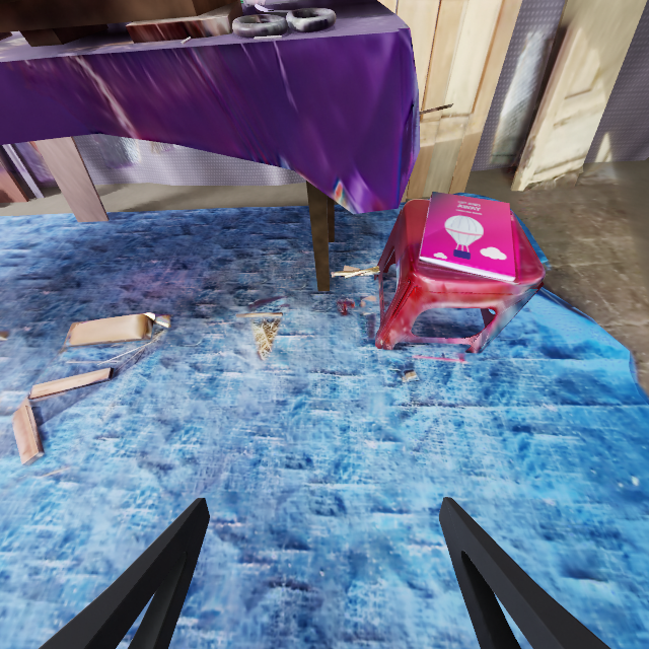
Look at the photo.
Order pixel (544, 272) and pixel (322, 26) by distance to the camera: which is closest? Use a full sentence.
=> Of pixel (544, 272) and pixel (322, 26), the camera is closer to pixel (322, 26).
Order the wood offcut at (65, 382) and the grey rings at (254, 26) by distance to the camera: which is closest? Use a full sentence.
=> Of the wood offcut at (65, 382) and the grey rings at (254, 26), the camera is closer to the grey rings.
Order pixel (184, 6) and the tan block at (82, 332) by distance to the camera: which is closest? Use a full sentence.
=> Of pixel (184, 6) and the tan block at (82, 332), the camera is closer to pixel (184, 6).
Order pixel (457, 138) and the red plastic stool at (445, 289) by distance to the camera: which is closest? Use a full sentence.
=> Of pixel (457, 138) and the red plastic stool at (445, 289), the camera is closer to the red plastic stool at (445, 289).
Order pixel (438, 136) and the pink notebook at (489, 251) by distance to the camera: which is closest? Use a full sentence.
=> Of pixel (438, 136) and the pink notebook at (489, 251), the camera is closer to the pink notebook at (489, 251).
